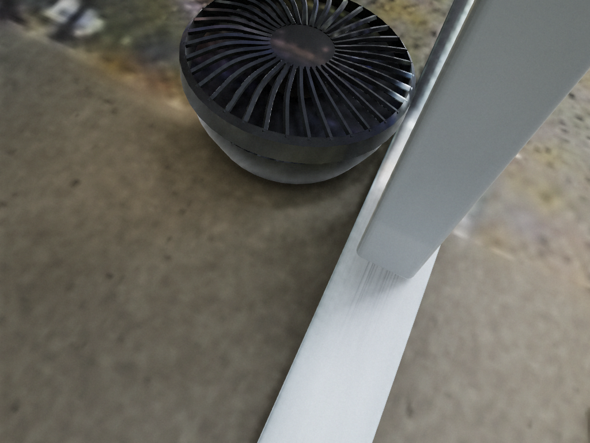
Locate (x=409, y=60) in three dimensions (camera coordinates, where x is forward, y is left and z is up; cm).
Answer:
(45.5, -10.3, 14.5)

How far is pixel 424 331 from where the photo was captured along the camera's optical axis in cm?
42.2

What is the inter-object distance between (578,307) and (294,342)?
0.822ft

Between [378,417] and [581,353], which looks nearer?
[378,417]

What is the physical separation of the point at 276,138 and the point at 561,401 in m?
0.308

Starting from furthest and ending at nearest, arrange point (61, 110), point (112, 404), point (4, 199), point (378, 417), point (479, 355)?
point (61, 110) > point (4, 199) > point (479, 355) > point (112, 404) > point (378, 417)

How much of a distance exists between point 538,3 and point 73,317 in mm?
378

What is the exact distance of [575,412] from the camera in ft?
1.321

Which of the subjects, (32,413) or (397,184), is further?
(32,413)

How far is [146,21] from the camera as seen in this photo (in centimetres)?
54.9

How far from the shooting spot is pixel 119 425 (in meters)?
0.372

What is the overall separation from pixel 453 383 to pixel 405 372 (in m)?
0.039

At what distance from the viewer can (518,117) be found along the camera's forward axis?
0.722 ft

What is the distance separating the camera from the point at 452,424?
0.391 meters

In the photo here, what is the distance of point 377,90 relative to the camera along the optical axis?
1.509 ft

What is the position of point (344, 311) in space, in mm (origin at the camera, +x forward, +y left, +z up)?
(384, -37, -68)

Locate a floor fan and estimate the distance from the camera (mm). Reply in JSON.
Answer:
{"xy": [330, 83], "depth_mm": 410}

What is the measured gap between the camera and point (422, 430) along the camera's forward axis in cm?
38.7
